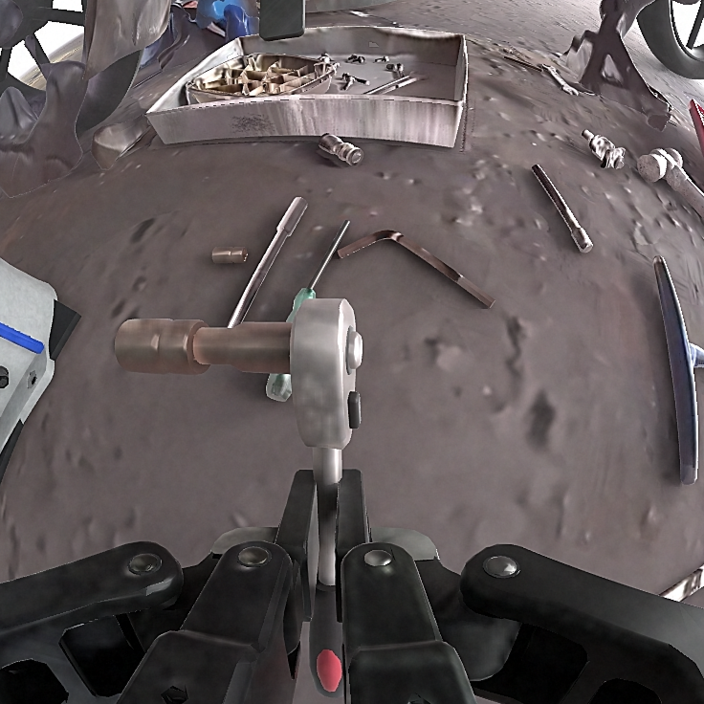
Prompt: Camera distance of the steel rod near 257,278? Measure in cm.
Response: About 24.3 cm

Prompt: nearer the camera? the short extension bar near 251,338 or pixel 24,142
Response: The short extension bar near 251,338

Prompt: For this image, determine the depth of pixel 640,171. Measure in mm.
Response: About 282 mm

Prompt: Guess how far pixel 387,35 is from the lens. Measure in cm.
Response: About 37.4 cm

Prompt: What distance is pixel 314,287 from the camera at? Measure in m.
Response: About 0.236 m

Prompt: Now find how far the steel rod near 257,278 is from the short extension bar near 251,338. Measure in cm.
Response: About 17.6 cm

